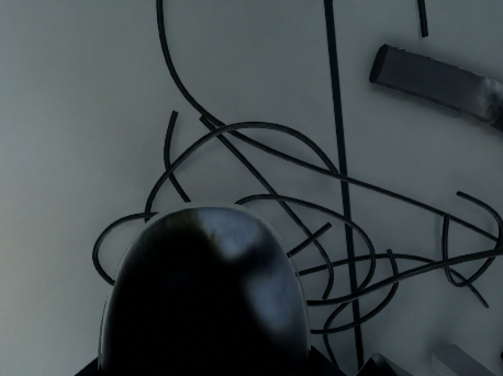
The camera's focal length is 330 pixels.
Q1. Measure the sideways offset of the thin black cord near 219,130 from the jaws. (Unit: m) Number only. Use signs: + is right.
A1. 0.004

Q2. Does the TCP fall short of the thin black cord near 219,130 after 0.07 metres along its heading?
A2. No

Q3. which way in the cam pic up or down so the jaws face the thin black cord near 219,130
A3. up

